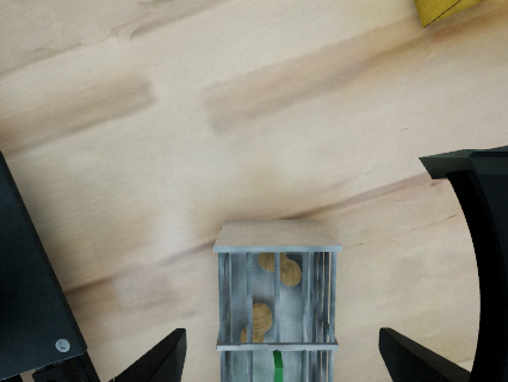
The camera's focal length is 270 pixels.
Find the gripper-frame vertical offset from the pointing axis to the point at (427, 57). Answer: 13.5cm up
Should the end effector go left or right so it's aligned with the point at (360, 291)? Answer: right
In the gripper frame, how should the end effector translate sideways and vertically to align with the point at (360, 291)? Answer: 6.2cm right / 1.4cm down
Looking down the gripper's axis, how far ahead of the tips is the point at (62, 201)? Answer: approx. 7.2cm
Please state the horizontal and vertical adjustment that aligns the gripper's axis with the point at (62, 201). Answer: 13.4cm left / 4.7cm up
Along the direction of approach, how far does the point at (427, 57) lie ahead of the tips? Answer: approx. 7.0cm
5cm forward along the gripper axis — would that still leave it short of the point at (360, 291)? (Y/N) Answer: Y
